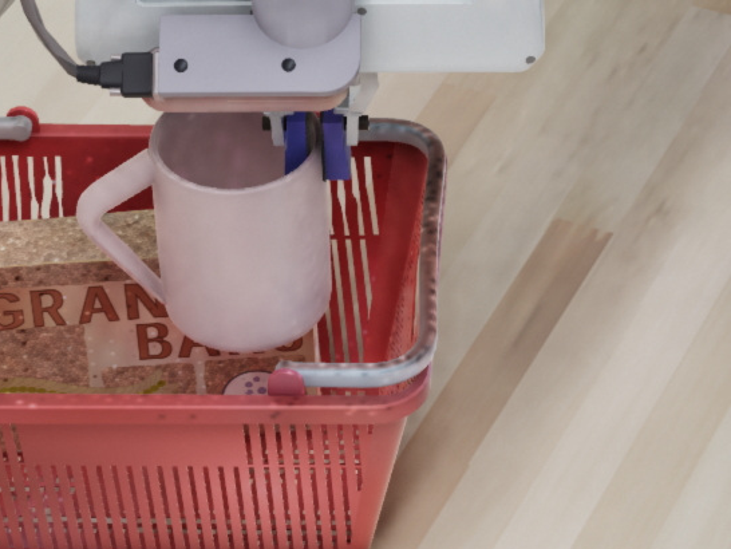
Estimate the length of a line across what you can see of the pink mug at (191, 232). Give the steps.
Physical size: about 10.8 cm
Edge pixels: (85, 234), (329, 230)
Size in the image = sqrt((329 - 85)^2 + (234 - 230)^2) = 244 px
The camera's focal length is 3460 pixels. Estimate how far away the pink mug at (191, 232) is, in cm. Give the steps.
Distance from the camera = focal length * physical size / size in the image = 3460 * 10.8 / 244 = 153.1 cm
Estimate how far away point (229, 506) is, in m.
1.624
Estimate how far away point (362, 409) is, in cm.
153.8
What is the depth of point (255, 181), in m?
1.586
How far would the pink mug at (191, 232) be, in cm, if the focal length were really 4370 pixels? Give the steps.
Distance from the camera = focal length * physical size / size in the image = 4370 * 10.8 / 244 = 193.4 cm
